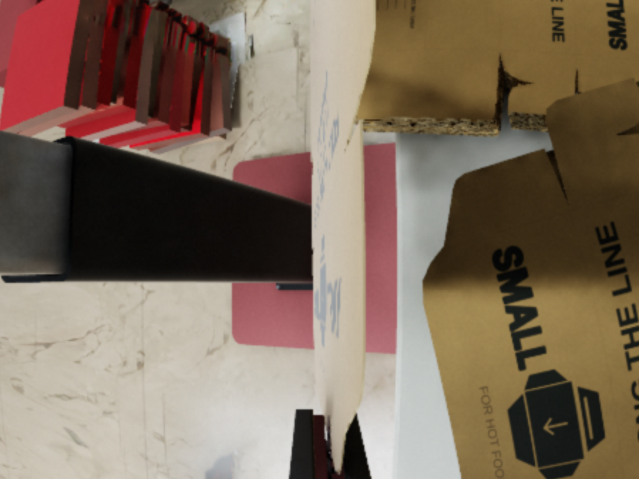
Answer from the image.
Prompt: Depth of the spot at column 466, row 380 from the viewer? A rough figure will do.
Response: The depth of the spot at column 466, row 380 is 19 centimeters.

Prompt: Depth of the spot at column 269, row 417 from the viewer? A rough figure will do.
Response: The depth of the spot at column 269, row 417 is 124 centimeters.

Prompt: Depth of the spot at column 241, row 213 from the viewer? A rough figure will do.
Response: The depth of the spot at column 241, row 213 is 77 centimeters.

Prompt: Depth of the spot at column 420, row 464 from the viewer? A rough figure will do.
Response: The depth of the spot at column 420, row 464 is 34 centimeters.

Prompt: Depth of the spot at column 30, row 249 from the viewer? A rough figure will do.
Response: The depth of the spot at column 30, row 249 is 44 centimeters.

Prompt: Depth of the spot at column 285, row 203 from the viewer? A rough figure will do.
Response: The depth of the spot at column 285, row 203 is 90 centimeters.

